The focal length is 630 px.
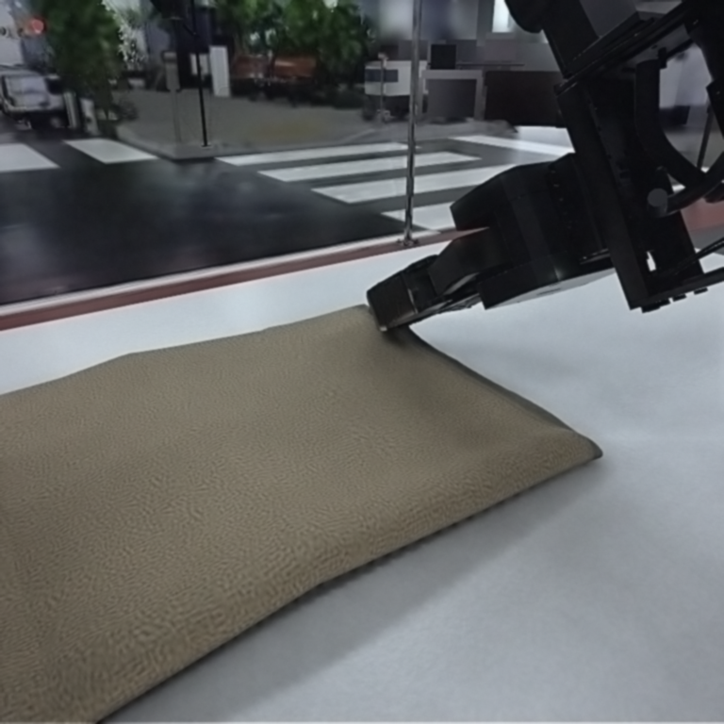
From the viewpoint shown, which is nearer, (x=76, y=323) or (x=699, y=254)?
(x=699, y=254)

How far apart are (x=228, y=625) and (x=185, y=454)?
0.304 ft

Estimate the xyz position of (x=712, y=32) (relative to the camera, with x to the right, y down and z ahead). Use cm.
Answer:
(11.7, -11.0, 21.1)

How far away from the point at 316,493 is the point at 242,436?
5.2 cm

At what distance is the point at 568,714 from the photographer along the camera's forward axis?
0.647ft

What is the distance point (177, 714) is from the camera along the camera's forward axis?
0.196 meters

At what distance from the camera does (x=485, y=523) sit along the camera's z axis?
276mm

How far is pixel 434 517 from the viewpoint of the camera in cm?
24.9

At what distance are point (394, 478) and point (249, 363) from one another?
0.134 meters

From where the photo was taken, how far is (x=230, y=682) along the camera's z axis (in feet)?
0.675

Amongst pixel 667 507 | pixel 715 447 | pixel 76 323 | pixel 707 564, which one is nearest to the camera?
pixel 707 564

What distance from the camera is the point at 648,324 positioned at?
0.477 meters

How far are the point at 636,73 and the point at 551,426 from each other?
16.5 cm

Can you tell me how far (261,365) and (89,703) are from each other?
0.207 m

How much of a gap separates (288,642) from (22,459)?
15.3cm

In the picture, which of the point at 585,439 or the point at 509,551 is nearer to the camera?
the point at 509,551

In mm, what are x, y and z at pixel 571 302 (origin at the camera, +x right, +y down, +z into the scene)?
(172, -49, 518)

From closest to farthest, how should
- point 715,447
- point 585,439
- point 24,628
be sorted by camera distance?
point 24,628 < point 585,439 < point 715,447

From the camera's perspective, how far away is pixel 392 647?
21.8cm

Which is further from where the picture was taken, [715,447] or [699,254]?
[715,447]

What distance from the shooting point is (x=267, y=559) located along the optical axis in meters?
0.215

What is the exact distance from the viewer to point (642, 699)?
0.662 ft

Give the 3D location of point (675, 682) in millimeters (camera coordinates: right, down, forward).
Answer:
(103, 105, 208)
